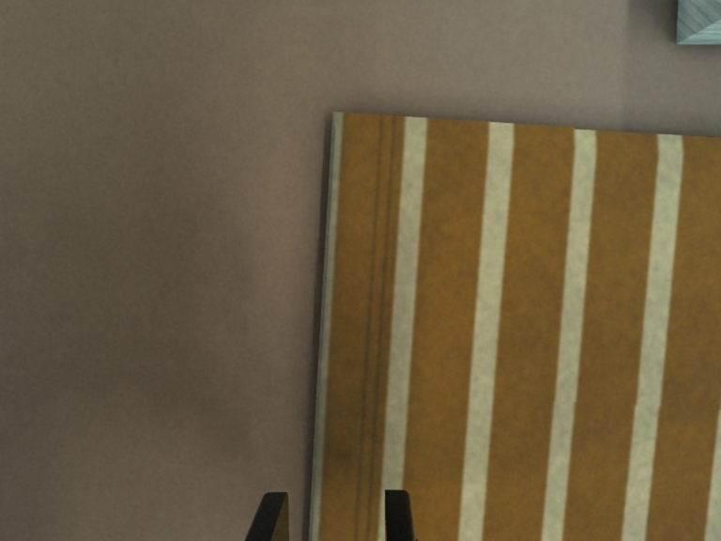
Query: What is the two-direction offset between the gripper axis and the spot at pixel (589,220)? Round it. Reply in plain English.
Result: To aim the arm at the spot at pixel (589,220), jog it 8 centimetres right and 8 centimetres up.
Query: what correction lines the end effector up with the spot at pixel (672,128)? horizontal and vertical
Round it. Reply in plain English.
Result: Pointing the fingers straight at the spot at pixel (672,128) calls for a shift of 10 centimetres right and 11 centimetres up.
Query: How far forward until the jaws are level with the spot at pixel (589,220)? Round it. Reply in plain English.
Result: The gripper's remaining advance to be level with the spot at pixel (589,220) is 4 centimetres.
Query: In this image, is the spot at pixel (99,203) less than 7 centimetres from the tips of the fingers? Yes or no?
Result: no
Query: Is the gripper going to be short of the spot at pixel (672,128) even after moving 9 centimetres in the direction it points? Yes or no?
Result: no
